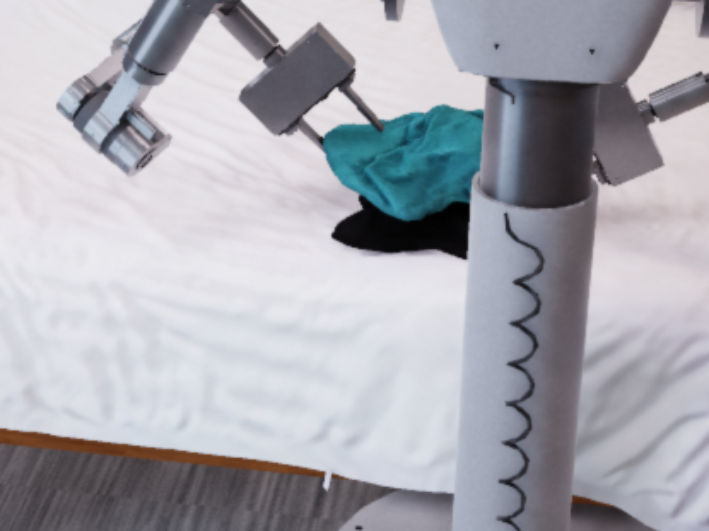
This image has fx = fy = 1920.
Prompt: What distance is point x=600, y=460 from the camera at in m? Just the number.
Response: 2.76

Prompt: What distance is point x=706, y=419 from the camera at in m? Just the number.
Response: 2.71

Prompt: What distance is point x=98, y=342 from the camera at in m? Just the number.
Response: 2.80

